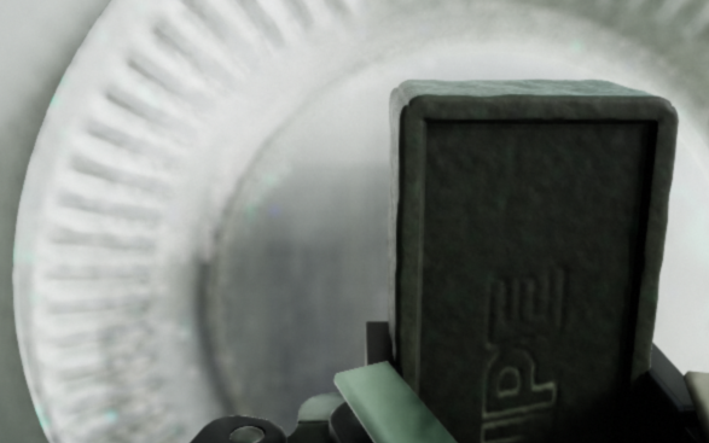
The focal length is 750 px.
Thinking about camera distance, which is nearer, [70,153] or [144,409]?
[70,153]

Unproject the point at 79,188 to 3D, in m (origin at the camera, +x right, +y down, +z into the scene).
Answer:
(-0.063, -0.007, 0.170)

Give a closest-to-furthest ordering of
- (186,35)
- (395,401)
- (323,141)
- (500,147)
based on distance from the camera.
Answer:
(395,401)
(500,147)
(186,35)
(323,141)

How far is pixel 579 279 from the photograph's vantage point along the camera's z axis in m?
0.139

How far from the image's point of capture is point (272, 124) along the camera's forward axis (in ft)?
0.602

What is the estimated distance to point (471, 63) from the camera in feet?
0.584

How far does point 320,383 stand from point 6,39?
0.116m

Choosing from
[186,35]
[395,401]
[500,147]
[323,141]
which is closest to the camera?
[395,401]

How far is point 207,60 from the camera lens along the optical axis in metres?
0.167

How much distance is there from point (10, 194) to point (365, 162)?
3.55 inches

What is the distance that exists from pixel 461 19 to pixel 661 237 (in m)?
0.072

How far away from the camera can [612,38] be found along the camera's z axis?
7.00 inches

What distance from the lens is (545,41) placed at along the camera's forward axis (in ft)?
0.584

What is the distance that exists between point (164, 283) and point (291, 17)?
7.4 cm

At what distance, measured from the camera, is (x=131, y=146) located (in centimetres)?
17.1

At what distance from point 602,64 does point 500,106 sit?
0.065 meters

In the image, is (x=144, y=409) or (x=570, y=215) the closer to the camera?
(x=570, y=215)

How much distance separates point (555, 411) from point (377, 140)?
0.075 m

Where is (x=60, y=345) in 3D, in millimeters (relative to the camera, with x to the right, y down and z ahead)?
(-71, 30, 182)

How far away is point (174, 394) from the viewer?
198 mm

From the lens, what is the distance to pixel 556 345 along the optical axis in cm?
14.2

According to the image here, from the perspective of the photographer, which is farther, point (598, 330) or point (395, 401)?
point (598, 330)

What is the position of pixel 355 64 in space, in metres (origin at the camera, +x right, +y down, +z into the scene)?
(0.000, -0.038, 0.180)
